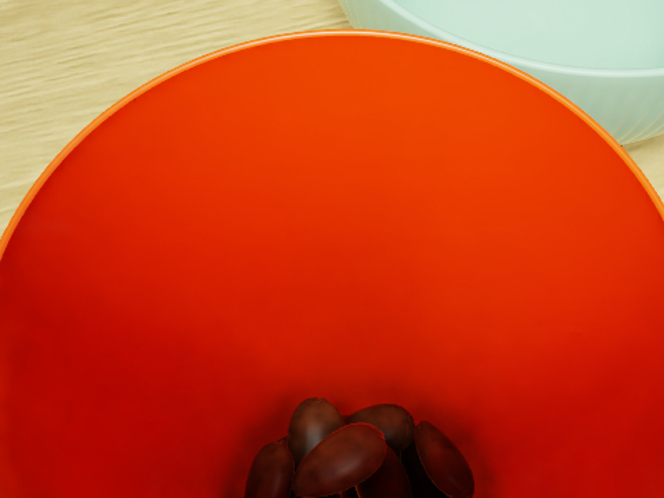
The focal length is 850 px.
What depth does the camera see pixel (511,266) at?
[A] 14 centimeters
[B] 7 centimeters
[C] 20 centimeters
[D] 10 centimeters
[A]

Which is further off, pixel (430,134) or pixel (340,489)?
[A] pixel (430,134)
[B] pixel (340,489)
[B]

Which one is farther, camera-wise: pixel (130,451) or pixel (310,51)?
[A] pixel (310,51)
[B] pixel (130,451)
[B]

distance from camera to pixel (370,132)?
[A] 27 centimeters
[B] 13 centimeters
[B]

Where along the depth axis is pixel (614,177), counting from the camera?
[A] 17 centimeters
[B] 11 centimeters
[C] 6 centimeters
[B]

